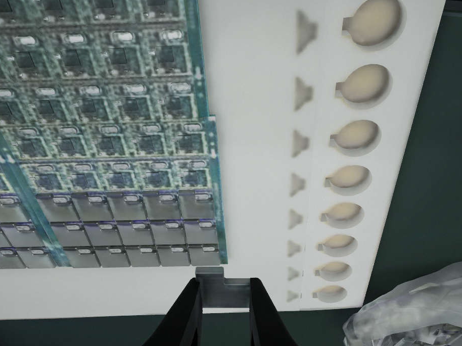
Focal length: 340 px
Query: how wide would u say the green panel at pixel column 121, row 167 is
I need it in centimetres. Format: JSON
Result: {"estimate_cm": 10.8}
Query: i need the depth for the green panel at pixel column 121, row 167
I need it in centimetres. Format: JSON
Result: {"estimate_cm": 17.1}
